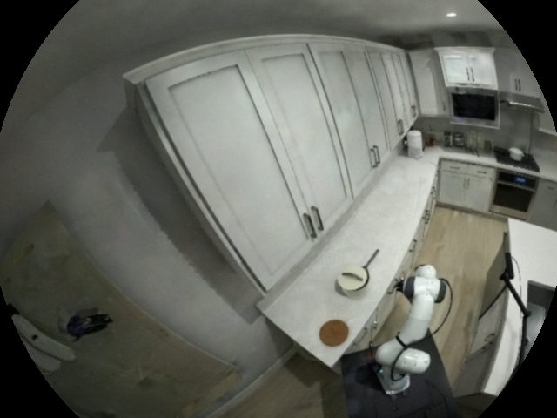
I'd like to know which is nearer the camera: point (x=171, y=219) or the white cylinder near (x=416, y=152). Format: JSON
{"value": "point (x=171, y=219)"}
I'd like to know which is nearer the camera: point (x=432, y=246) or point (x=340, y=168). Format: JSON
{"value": "point (x=340, y=168)"}
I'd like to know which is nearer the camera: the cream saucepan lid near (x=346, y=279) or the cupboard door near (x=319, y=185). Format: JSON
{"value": "cupboard door"}
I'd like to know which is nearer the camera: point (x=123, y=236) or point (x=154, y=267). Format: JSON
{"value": "point (x=123, y=236)"}
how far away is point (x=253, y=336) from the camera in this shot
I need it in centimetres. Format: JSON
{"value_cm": 133.1}
